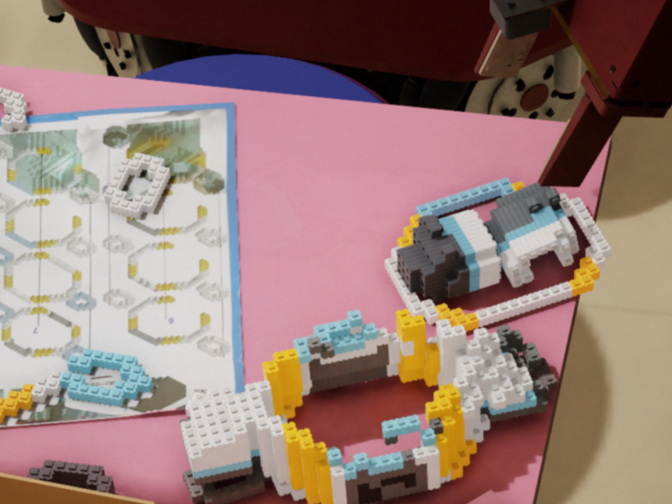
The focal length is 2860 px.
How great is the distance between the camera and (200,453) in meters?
1.377

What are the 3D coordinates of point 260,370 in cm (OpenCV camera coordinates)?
(-3.8, 6.0, 145.7)

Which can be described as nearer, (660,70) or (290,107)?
(660,70)

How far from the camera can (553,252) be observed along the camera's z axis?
1501 mm

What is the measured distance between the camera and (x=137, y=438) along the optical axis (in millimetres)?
1432

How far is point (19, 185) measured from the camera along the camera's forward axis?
1.550 meters

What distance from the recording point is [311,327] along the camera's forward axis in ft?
4.837

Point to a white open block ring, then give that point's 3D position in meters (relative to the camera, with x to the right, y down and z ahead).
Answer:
(15, 106), at (-0.177, -0.080, 1.581)

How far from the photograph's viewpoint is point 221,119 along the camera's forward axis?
1.575m

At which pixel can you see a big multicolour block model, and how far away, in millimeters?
(264, 434), 1376 millimeters

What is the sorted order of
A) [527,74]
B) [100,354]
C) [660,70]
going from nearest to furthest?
[660,70], [100,354], [527,74]

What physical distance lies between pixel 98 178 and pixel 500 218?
0.224 metres

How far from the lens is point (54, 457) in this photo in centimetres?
142.6

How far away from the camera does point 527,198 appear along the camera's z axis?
1483 mm

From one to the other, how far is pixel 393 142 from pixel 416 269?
11.6cm

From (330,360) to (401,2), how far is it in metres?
0.770

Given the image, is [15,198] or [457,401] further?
[15,198]

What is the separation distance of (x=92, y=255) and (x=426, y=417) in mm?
228

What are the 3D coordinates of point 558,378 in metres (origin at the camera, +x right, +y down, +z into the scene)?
(0.112, 0.064, 1.444)
